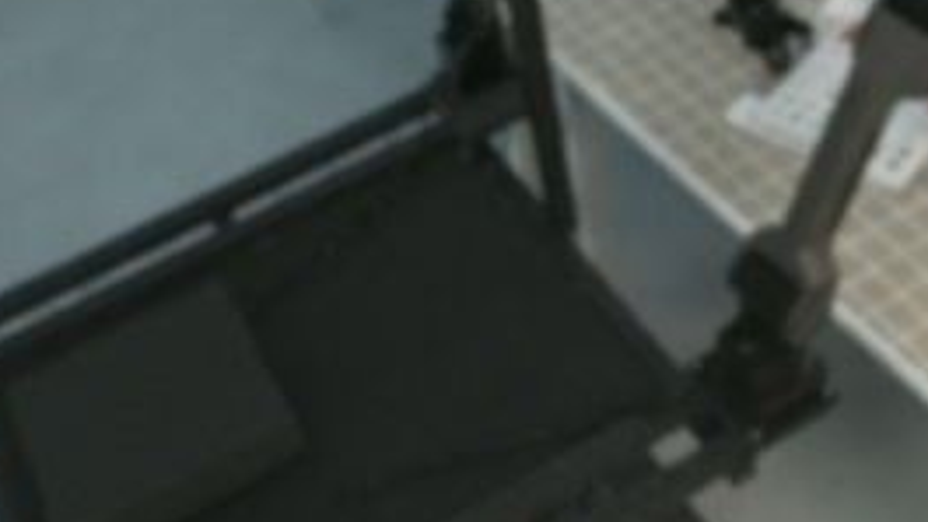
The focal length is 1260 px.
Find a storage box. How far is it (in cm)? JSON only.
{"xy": [204, 408], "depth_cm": 136.2}
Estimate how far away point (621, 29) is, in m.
1.752
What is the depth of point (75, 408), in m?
1.386
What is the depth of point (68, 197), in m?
2.769
